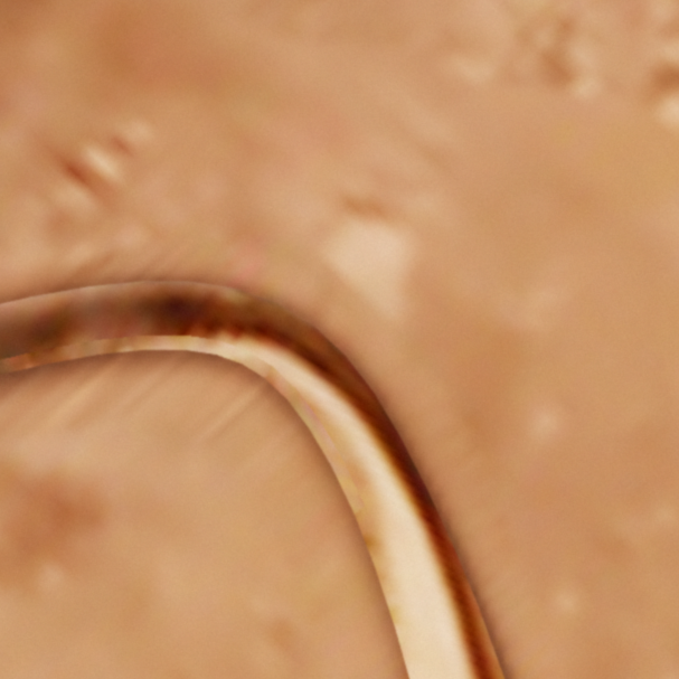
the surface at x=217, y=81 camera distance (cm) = 61.4
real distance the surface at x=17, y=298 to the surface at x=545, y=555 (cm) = 6.3
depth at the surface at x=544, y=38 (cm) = 61.6
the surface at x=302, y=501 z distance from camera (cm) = 59.4
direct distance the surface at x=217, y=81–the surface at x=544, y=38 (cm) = 3.6
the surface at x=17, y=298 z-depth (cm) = 60.3
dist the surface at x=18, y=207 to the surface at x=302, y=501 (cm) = 4.6
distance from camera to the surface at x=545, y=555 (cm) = 59.2
